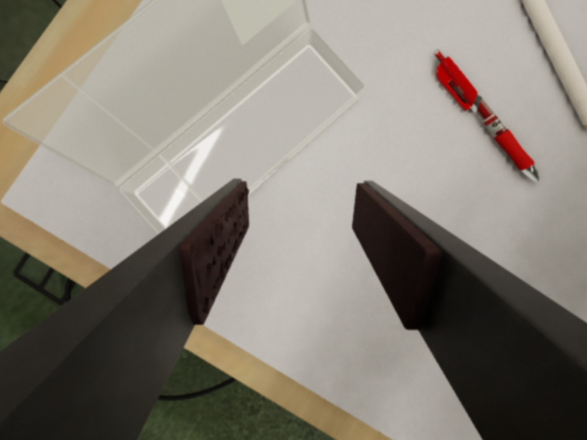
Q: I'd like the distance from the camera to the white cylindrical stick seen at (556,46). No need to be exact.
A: 22 cm.
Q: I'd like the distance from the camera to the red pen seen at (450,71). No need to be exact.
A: 22 cm.
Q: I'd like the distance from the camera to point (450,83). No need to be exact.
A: 23 cm.
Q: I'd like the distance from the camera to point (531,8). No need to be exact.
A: 23 cm.
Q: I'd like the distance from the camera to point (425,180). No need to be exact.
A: 22 cm.
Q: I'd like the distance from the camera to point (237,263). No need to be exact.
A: 21 cm.
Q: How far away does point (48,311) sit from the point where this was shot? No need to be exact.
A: 83 cm.
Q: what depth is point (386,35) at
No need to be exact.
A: 23 cm.
